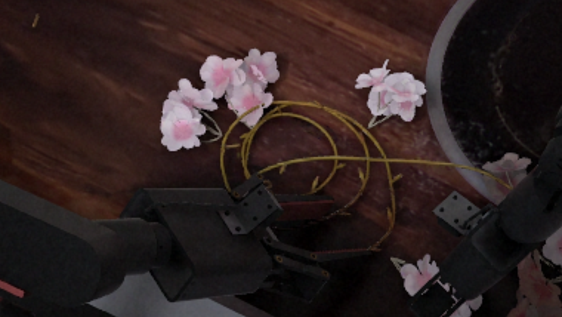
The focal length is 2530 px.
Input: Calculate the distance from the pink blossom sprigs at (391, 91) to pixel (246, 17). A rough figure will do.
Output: 0.2 metres
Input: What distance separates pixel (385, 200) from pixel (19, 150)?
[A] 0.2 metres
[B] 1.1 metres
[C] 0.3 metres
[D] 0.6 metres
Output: C
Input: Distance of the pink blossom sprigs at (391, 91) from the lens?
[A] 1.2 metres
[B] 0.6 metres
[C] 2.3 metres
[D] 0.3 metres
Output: C
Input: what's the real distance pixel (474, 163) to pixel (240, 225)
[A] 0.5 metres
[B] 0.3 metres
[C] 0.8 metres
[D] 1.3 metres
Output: B
